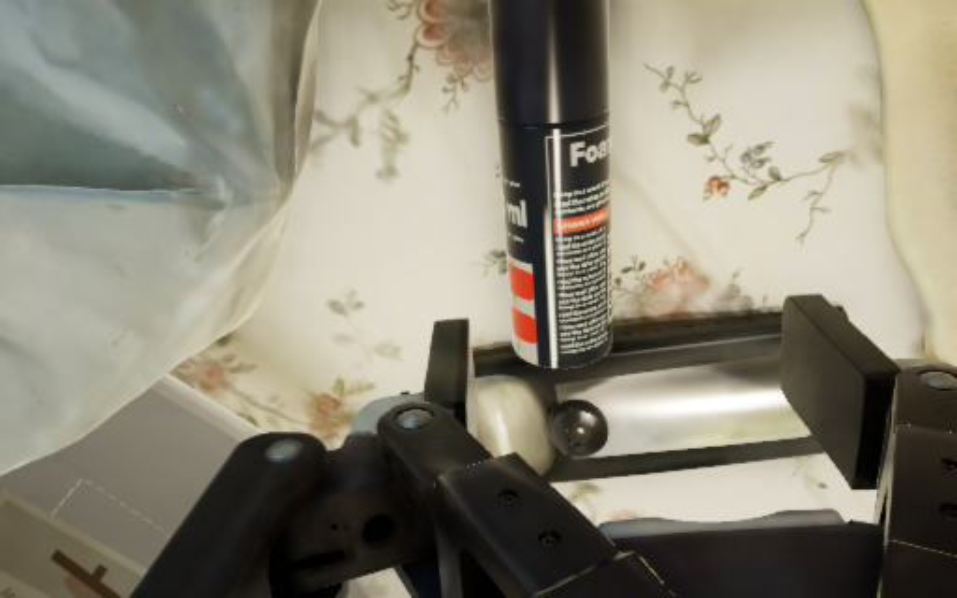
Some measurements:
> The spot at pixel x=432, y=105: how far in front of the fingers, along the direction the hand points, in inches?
Around 4.6 inches
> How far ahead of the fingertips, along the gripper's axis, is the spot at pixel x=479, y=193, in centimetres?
Around 11.9 centimetres
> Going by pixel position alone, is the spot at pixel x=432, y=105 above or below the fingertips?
Above
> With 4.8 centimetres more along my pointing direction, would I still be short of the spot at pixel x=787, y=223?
Yes
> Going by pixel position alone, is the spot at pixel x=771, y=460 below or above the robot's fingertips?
Below
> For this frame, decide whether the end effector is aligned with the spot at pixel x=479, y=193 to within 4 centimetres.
Yes
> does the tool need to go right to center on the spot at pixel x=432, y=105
No
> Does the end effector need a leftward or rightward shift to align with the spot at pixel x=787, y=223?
Right
